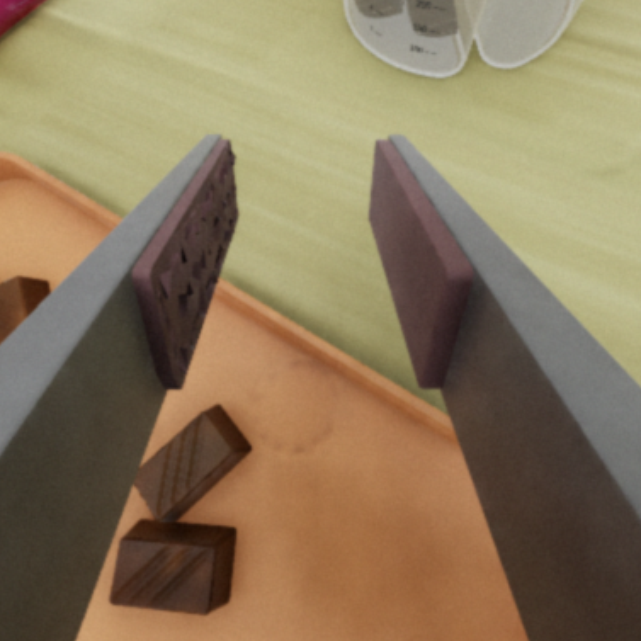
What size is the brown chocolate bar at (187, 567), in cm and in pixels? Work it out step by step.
Real span ≈ 3.7 cm
Edges: (115, 560), (232, 572)
Span in pixels = √((232 − 115)² + (572 − 560)²) = 118 px
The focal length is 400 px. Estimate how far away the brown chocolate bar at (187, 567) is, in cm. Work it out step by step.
Depth = focal length × real span ÷ span in pixels = 400 × 3.7 ÷ 118 = 12.5 cm
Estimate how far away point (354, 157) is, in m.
0.190
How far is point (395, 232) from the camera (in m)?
0.068
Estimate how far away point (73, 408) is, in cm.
3.2
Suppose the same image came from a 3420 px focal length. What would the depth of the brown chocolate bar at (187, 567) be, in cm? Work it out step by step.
Depth = focal length × real span ÷ span in pixels = 3420 × 3.7 ÷ 118 = 107.2 cm
